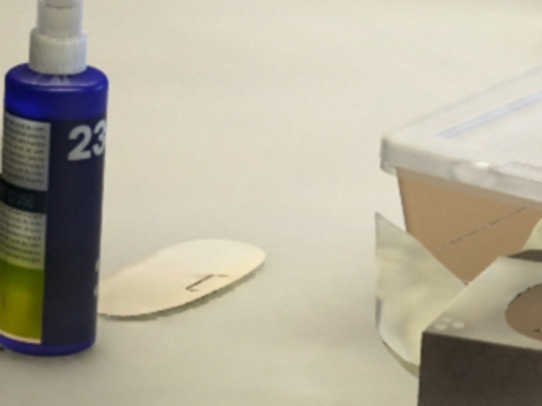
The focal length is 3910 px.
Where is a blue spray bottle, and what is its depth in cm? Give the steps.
Pixel: (38, 295)
Endpoints: (45, 357), (56, 74)
Size in pixels = sqrt((56 - 45)**2 + (357 - 74)**2) = 283 px
Real size ~ 14.1 cm
Depth = focal length * real size / size in pixels = 3910 * 14.1 / 283 = 194.8 cm
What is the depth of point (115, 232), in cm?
210.9
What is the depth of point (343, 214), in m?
2.170
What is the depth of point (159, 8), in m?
2.569
